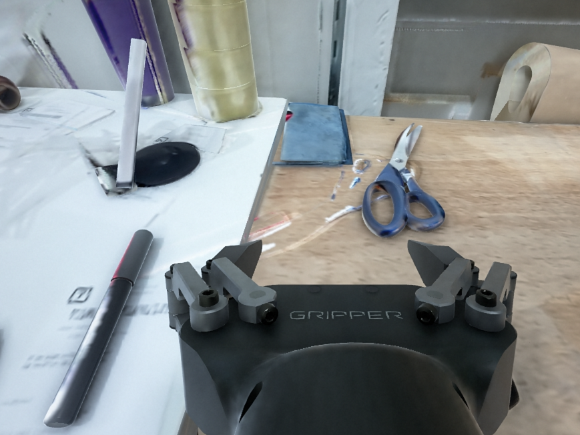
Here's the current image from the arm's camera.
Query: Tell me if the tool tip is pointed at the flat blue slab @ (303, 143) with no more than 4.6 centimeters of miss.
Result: no
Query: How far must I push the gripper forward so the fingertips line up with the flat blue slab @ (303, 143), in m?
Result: 0.193
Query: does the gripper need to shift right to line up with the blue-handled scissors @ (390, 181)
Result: yes
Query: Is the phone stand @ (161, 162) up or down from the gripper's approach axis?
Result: up
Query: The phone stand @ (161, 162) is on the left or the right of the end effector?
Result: left
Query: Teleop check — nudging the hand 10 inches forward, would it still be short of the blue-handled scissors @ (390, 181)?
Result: no
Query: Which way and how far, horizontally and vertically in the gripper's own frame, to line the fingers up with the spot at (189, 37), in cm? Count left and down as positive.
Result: 17.3, -19.0
